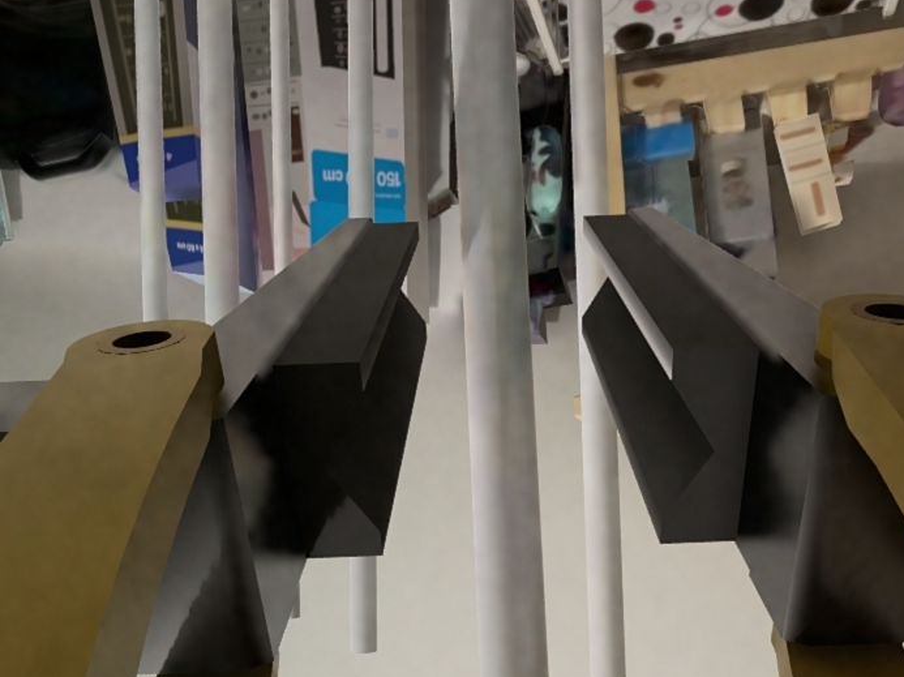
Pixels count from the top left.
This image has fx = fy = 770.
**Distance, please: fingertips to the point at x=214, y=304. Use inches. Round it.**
7 inches.

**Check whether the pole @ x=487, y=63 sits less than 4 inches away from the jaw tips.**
Yep.

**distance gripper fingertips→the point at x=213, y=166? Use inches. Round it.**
7 inches.

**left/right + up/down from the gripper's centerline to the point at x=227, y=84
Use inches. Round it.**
4 inches left; 1 inch up.

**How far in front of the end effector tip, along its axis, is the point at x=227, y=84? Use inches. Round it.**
7 inches.

